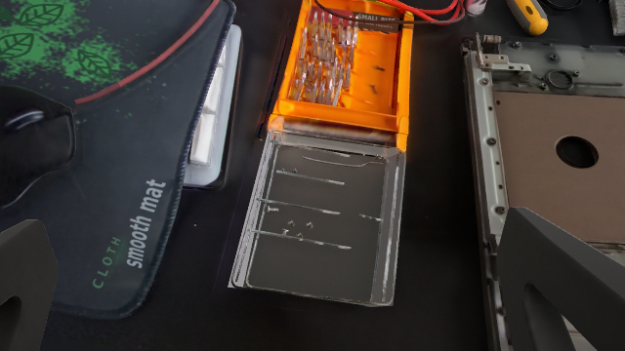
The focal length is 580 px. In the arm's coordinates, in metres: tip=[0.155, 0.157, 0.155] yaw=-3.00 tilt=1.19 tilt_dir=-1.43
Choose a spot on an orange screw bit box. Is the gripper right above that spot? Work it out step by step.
Orange screw bit box: pixel (353, 80)
Where the gripper would land: below the picture
Error right in the picture ~ 0.036 m
Error up in the picture ~ 0.231 m
Picture right, in the arm's axes = (cos(yaw), sin(yaw)) = (cos(-3.00), sin(-3.00)) = (-0.990, -0.141)
Picture up, in the arm's axes = (-sin(yaw), cos(yaw)) = (0.141, -0.990)
Move = error right * picture right + error up * picture up = 0.036 * (-0.990, -0.141) + 0.231 * (0.141, -0.990) = (-0.003, -0.234) m
Goal = tip + move = (0.155, 0.157) + (-0.003, -0.234) = (0.152, -0.077) m
Length of the move = sqrt((-0.003)**2 + (-0.234)**2) = 0.234 m
Lined up (within 0.02 m)? 0.234 >= 0.02, so no
